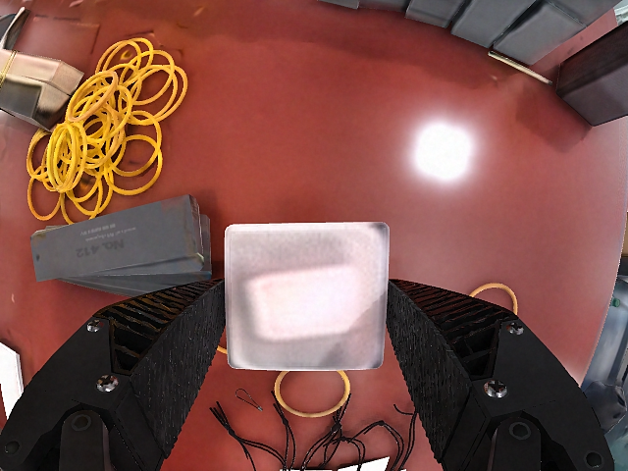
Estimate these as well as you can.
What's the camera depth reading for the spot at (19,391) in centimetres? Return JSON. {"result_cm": 18.0}
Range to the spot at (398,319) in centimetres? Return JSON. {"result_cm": 9.5}
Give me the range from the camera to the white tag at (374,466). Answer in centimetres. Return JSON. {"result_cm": 19.0}
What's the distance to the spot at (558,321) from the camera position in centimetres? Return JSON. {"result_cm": 19.3}
